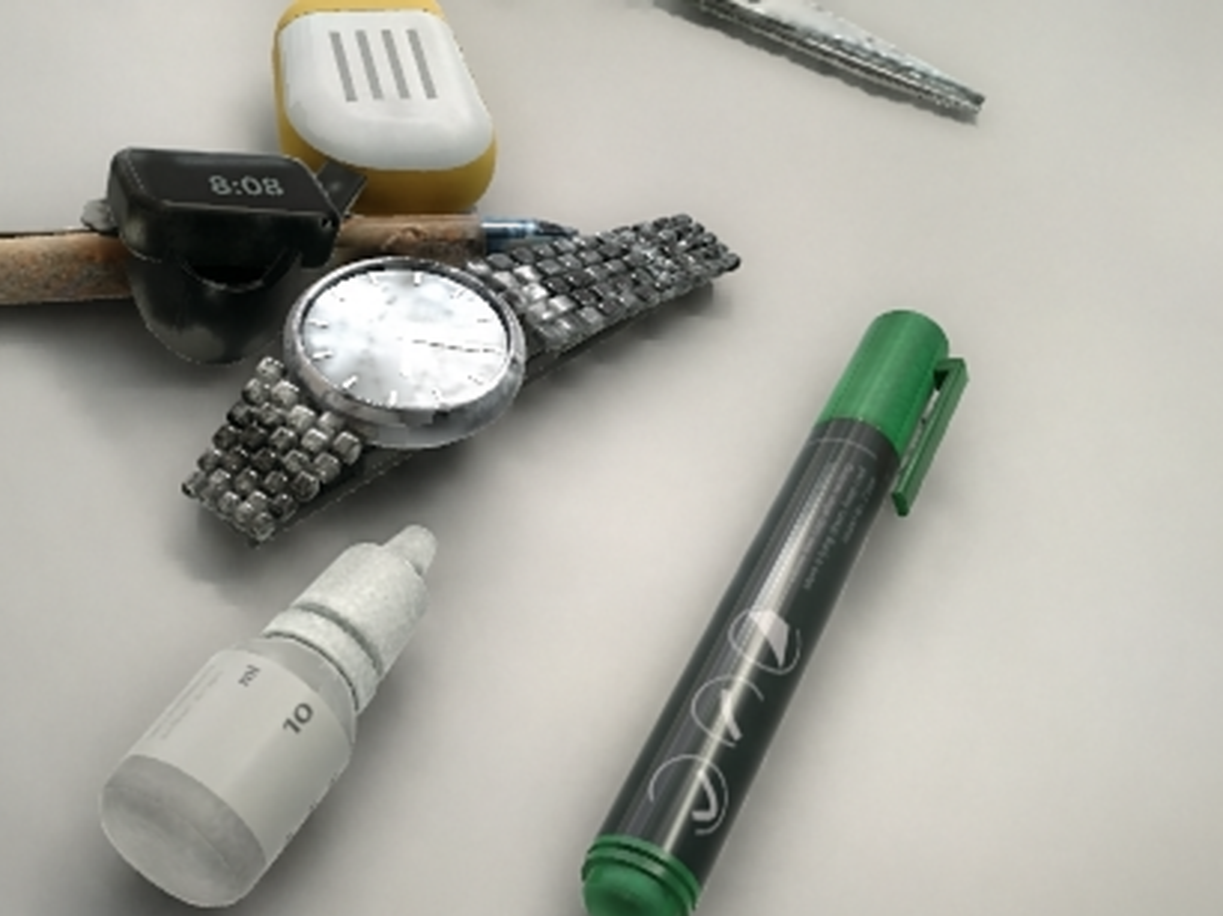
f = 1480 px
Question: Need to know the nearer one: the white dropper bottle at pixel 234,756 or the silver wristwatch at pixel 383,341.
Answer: white dropper bottle

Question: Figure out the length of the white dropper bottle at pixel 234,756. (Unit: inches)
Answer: 1.4

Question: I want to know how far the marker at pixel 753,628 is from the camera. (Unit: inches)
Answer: 8.4

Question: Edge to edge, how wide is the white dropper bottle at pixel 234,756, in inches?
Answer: 0.9

